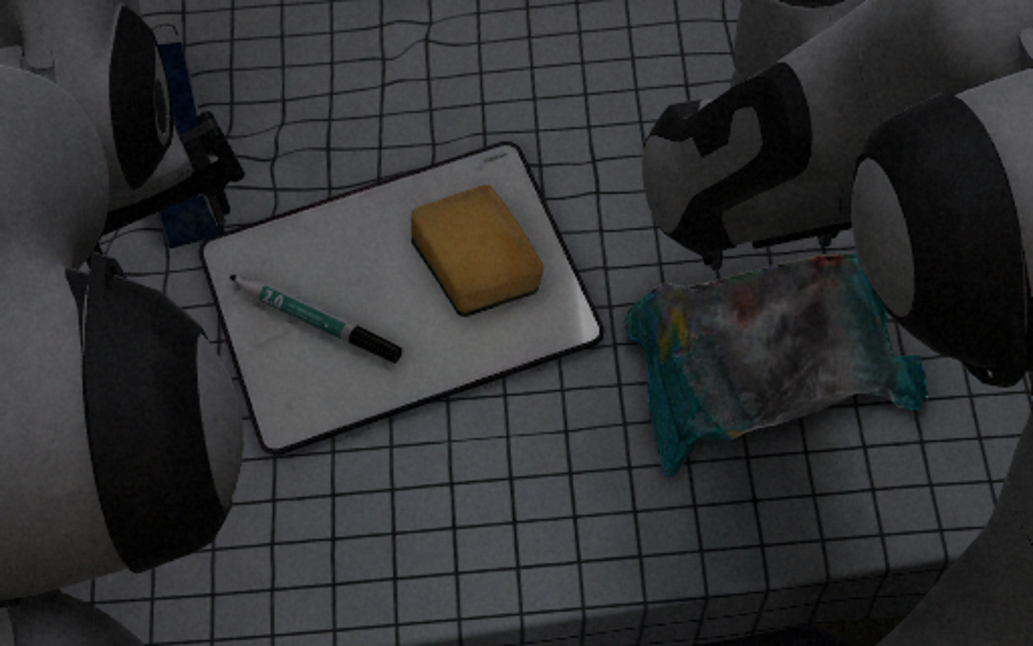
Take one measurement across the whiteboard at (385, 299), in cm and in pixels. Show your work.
True span: about 30.3 cm
Edge pixels: (230, 351), (562, 240)
Apparent span = sqrt((562 - 230)^2 + (351 - 240)^2) = 350 px
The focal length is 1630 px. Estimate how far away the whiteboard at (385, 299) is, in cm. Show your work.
Depth = focal length * true span / apparent span = 1630 * 30.3 / 350 = 141.1 cm
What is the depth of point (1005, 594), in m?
0.767
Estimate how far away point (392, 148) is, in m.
1.497
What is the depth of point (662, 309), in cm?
137.9
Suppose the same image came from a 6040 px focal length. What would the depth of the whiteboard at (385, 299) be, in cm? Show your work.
Depth = focal length * true span / apparent span = 6040 * 30.3 / 350 = 522.9 cm
